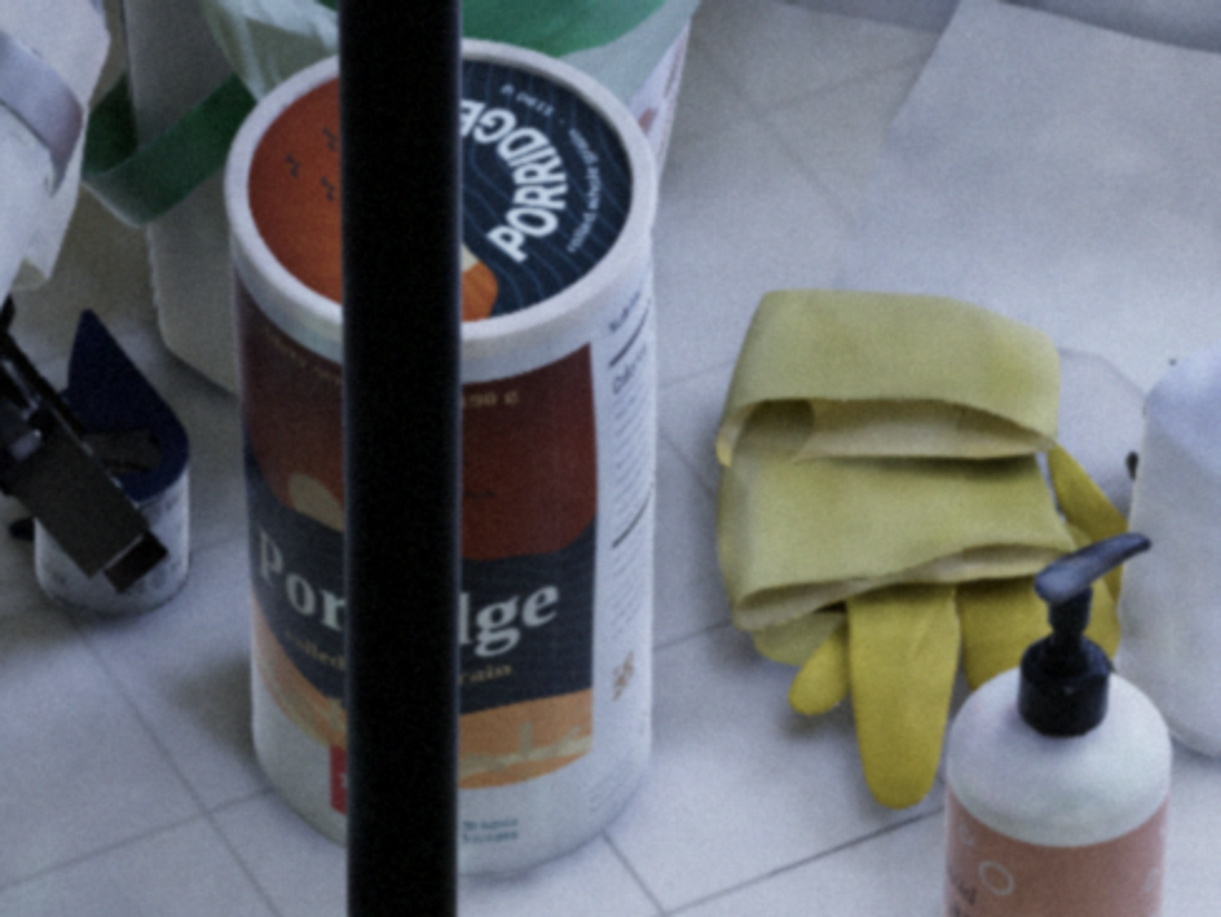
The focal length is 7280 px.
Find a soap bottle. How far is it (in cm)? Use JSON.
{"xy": [1091, 890], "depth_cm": 218.1}
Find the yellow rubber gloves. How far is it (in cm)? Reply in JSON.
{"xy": [832, 428], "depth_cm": 239.7}
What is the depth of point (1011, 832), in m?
2.169
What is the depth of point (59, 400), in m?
2.297
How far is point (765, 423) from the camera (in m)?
2.401
